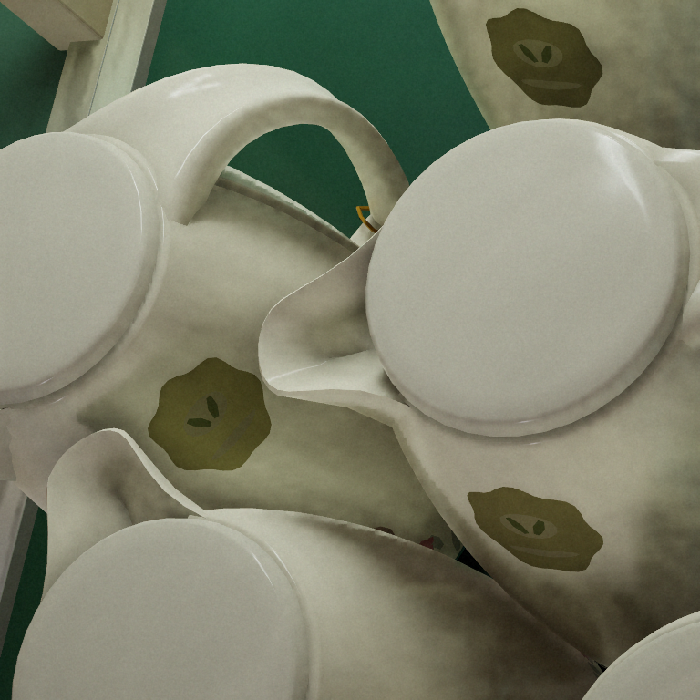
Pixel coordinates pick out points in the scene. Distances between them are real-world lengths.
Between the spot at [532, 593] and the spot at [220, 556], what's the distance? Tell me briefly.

Roughly 10.6 centimetres in a straight line.

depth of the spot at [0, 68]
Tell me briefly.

Close to 85.7 centimetres.

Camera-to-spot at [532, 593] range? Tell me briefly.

Close to 51.0 centimetres.

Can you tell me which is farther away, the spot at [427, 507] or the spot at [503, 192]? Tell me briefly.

The spot at [427, 507], I'd say.

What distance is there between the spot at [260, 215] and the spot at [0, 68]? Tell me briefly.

Around 35.3 centimetres.

